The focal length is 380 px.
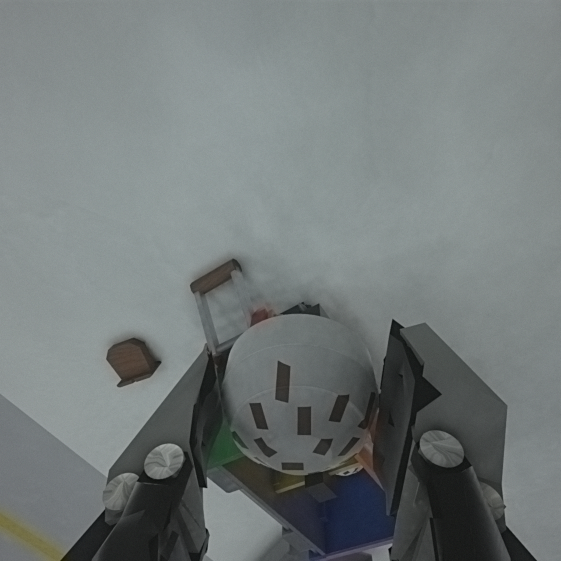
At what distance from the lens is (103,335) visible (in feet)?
1.19

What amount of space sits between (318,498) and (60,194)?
30.2cm

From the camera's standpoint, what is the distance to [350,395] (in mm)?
101

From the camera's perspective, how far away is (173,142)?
0.27 metres

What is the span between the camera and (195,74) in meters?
0.24

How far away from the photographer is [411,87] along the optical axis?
0.801 ft

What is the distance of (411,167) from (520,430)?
32.4 centimetres

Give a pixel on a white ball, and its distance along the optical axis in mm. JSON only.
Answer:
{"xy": [275, 388], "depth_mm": 99}

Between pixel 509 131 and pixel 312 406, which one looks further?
pixel 509 131

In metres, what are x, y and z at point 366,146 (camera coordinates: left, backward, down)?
(-0.059, -0.264, -0.092)

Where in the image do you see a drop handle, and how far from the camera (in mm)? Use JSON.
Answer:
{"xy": [235, 272], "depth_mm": 302}

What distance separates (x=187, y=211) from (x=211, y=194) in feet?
0.08

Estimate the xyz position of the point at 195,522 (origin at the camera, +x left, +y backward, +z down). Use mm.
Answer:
(20, -89, 56)

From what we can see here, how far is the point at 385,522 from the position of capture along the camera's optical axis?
1.064 ft

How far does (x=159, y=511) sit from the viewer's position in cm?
7.1

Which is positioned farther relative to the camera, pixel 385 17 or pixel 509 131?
pixel 509 131

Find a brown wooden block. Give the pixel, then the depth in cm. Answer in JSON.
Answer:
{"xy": [132, 353], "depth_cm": 35.5}

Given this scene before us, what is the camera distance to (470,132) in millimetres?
257

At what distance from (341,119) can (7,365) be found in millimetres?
393

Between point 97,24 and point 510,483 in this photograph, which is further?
point 510,483
